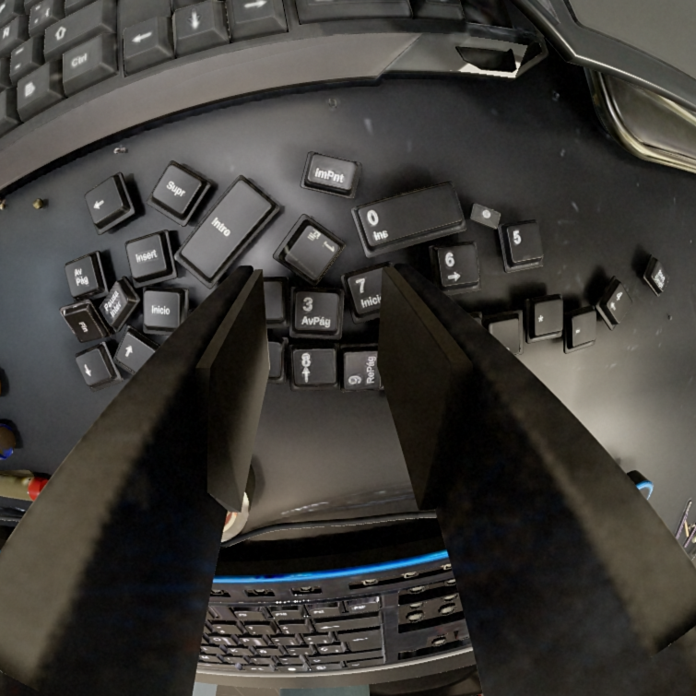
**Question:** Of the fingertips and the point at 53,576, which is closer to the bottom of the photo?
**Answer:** The point at 53,576.

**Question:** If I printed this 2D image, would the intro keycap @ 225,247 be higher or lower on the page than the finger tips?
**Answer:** Higher.

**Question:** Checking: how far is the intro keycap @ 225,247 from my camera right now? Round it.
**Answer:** 11 centimetres.

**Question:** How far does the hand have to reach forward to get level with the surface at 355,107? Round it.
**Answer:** 4 centimetres.

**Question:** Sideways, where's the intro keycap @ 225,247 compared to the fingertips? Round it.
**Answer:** Left: 3 centimetres.

